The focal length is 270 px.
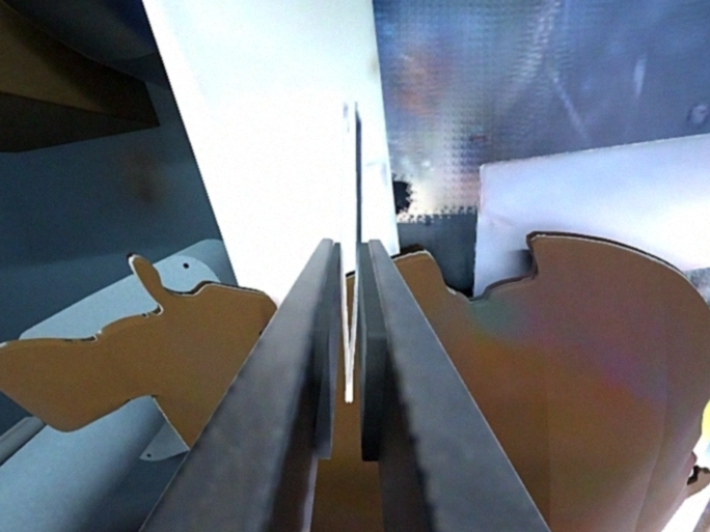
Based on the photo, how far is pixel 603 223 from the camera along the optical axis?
0.174 meters

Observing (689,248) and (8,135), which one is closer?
(689,248)

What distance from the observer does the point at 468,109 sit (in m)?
0.151

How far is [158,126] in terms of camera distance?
79.6 centimetres

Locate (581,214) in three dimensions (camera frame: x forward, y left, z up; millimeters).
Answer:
(171, -142, 32)

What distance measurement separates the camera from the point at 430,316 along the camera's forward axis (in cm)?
17.4

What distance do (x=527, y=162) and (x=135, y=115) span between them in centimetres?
93.4

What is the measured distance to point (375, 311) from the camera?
0.151 feet

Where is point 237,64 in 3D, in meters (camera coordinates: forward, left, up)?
(0.145, 0.063, 0.107)

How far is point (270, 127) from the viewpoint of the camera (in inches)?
6.13

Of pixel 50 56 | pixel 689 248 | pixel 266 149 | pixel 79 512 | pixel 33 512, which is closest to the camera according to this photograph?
pixel 266 149

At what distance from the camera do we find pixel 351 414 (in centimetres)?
19.6

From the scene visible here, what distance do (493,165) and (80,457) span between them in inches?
28.20

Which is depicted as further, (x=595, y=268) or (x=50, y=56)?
(x=50, y=56)

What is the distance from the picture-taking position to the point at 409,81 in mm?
146

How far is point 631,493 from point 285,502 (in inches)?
11.86

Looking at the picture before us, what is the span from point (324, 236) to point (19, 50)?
0.724 m
